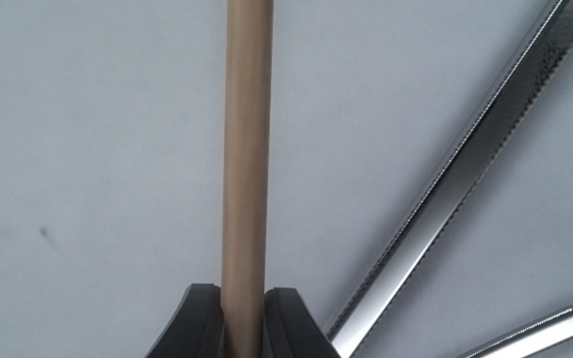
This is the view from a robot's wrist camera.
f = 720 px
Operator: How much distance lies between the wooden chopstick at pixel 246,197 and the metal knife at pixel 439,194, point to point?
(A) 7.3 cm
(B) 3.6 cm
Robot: A
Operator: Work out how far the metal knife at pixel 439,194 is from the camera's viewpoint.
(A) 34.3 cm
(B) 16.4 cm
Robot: B
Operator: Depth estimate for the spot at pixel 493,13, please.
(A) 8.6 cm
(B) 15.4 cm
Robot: B
